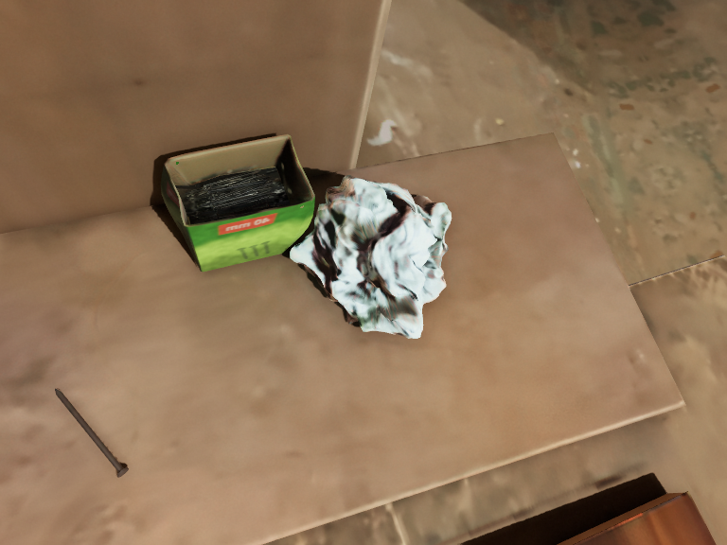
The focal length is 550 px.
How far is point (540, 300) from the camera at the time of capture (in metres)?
0.41

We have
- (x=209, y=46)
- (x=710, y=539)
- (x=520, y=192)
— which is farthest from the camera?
(x=520, y=192)

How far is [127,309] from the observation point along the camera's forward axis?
1.192 ft

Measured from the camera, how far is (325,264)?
1.195 ft

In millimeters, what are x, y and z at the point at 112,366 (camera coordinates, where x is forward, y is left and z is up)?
(348, 159, -59)

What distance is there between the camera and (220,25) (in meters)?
0.27

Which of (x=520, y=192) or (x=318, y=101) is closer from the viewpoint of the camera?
(x=318, y=101)

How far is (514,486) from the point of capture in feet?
1.19

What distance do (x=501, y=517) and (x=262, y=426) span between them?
164 mm

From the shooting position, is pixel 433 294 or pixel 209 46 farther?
pixel 433 294

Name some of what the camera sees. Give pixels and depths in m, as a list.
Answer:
- dark nails (203, 212): 0.341 m
- green nail box (252, 241): 0.357 m
- crumpled paper (385, 252): 0.354 m
- loose steel nail (115, 463): 0.323 m

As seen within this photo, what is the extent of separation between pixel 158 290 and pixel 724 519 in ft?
1.35

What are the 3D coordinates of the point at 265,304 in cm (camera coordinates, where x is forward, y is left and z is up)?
(37.8, 6.7, -2.2)

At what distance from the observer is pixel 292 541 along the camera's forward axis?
33.4cm

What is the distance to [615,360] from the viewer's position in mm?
396

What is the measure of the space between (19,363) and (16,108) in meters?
0.16

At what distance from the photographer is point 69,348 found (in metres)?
0.35

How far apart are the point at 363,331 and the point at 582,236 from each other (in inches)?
7.60
